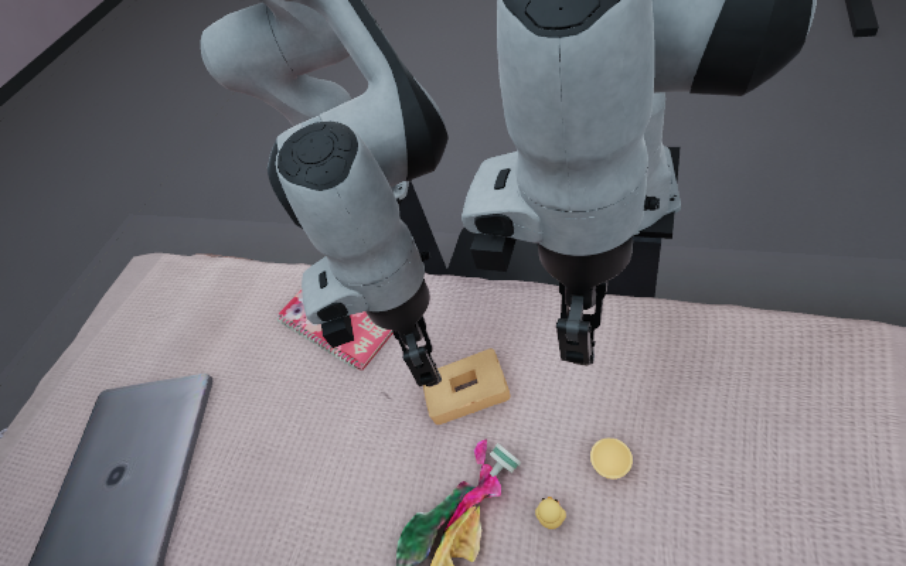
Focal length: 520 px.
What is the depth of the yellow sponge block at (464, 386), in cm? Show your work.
Real size ≈ 11.4 cm
Edge pixels: (426, 400), (502, 373)
Size in the image = √((502 − 426)² + (400 − 373)²) = 81 px
Distance = focal length × real size / size in the image = 520 × 11.4 / 81 = 73.2 cm
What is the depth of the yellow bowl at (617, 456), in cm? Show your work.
Real size ≈ 4.9 cm
Edge pixels: (596, 443), (626, 473)
Size in the image = √((626 − 596)² + (473 − 443)²) = 42 px
Distance = focal length × real size / size in the image = 520 × 4.9 / 42 = 60.7 cm
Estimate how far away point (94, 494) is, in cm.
77.9
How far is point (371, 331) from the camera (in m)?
0.84
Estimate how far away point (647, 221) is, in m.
0.83
